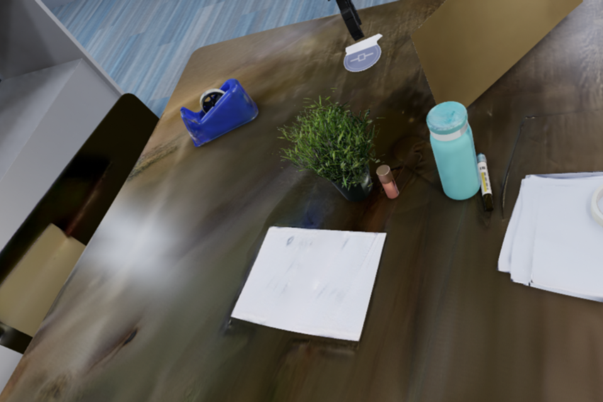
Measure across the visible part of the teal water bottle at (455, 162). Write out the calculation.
Physical size ≈ 6.7 cm
Edge pixels: (437, 167), (475, 157)
Apparent size = √((475 − 437)² + (167 − 157)²) = 39 px
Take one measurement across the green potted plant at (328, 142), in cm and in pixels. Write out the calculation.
Physical size ≈ 16.7 cm
Edge pixels: (291, 129), (375, 159)
Apparent size = √((375 − 291)² + (159 − 129)²) = 89 px
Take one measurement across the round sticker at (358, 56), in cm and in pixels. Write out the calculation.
Physical size ≈ 10.4 cm
Edge pixels: (343, 63), (380, 48)
Apparent size = √((380 − 343)² + (63 − 48)²) = 40 px
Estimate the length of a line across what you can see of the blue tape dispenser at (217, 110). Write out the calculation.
Physical size ≈ 19.4 cm
Edge pixels: (186, 127), (249, 95)
Apparent size = √((249 − 186)² + (127 − 95)²) = 71 px
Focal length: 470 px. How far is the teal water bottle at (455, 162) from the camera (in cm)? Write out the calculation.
Distance from the camera = focal length × physical size / apparent size = 470 × 6.7 / 39 = 80.7 cm
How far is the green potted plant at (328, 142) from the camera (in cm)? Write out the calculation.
Distance from the camera = focal length × physical size / apparent size = 470 × 16.7 / 89 = 88.2 cm
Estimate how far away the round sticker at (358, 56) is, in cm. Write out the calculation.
Distance from the camera = focal length × physical size / apparent size = 470 × 10.4 / 40 = 122.2 cm
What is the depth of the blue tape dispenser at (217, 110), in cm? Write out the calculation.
Distance from the camera = focal length × physical size / apparent size = 470 × 19.4 / 71 = 128.4 cm
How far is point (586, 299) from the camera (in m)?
0.713
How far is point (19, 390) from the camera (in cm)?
109.1
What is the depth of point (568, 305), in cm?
71.9
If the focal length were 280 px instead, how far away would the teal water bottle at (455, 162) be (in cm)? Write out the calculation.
Distance from the camera = focal length × physical size / apparent size = 280 × 6.7 / 39 = 48.1 cm
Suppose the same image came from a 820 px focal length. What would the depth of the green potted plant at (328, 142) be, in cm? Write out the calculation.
Distance from the camera = focal length × physical size / apparent size = 820 × 16.7 / 89 = 153.9 cm
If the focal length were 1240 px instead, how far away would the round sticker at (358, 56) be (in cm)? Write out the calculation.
Distance from the camera = focal length × physical size / apparent size = 1240 × 10.4 / 40 = 322.4 cm
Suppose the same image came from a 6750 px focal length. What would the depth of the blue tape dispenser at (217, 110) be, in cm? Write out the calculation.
Distance from the camera = focal length × physical size / apparent size = 6750 × 19.4 / 71 = 1844.4 cm
